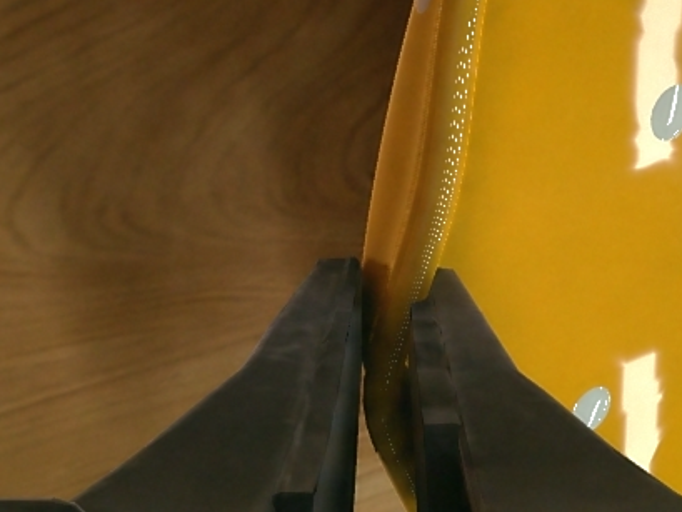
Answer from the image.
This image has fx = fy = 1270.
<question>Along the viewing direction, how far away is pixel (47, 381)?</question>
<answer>19.7 centimeters</answer>
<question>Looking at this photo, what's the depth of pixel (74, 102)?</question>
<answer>17.6 centimeters</answer>
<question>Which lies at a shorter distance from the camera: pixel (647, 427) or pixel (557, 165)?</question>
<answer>Pixel (557, 165)</answer>
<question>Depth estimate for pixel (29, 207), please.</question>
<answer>18.1 centimeters</answer>
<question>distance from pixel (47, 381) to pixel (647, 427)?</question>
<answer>9.1 centimeters</answer>
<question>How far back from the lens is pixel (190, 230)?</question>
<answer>19.6 centimeters</answer>
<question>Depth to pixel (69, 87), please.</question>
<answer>17.5 centimeters</answer>
